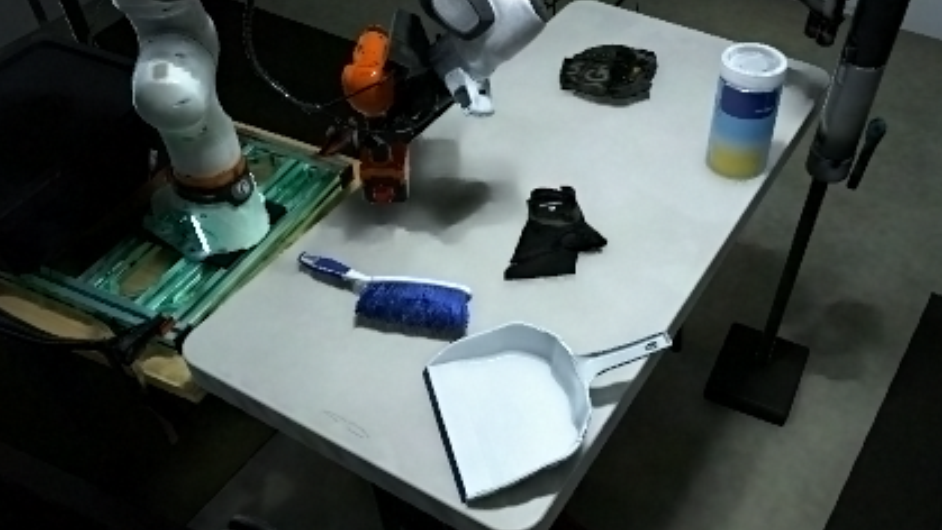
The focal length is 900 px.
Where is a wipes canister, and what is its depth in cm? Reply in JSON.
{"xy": [736, 144], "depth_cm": 152.4}
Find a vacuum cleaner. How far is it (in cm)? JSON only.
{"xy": [761, 376], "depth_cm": 231.4}
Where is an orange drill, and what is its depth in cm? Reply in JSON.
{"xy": [376, 169], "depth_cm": 142.7}
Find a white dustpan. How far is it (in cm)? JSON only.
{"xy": [524, 414], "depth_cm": 122.3}
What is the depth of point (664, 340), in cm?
123.6
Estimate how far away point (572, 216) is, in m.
1.461
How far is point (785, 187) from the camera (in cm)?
292.3
